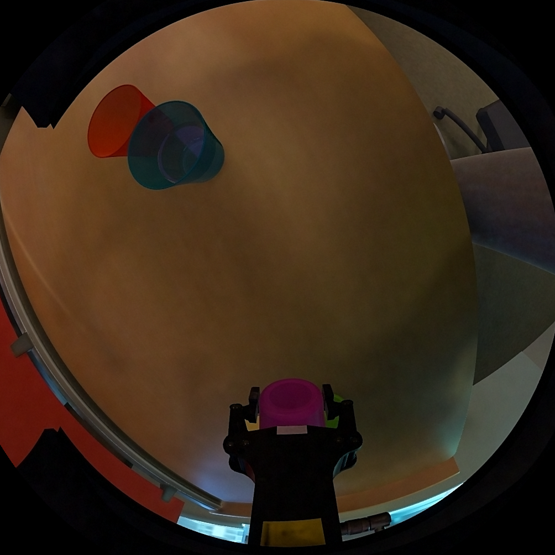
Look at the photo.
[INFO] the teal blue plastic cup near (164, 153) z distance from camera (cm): 17.1
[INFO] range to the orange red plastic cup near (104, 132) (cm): 14.8
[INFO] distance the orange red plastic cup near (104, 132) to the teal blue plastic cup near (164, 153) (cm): 8.4
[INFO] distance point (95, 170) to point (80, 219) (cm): 8.0
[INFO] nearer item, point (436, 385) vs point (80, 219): point (80, 219)
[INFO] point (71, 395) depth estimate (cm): 37.1
